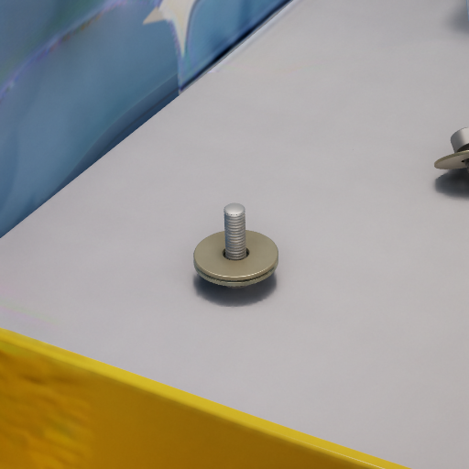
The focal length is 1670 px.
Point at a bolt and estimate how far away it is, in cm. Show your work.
Position in the image: (236, 229)
Opposite edges: (234, 202), (236, 260)
Size in pixels = √((236 - 234)² + (260 - 202)²) = 58 px
Physical size ≈ 2.3 cm
Distance = focal length · physical size / size in pixels = 1670 · 2.3 / 58 = 66.2 cm
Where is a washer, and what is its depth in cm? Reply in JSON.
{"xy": [234, 270], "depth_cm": 62.7}
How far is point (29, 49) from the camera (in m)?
0.663
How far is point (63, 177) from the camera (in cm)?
71.6
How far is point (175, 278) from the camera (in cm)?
64.7
